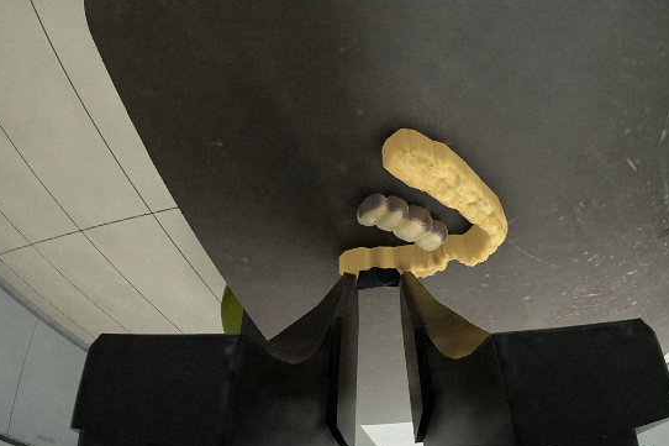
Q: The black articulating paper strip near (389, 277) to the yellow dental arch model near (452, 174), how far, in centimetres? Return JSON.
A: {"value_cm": 5.2}
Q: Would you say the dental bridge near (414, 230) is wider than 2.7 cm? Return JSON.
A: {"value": false}
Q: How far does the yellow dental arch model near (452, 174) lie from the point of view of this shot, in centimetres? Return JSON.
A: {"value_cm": 10.7}
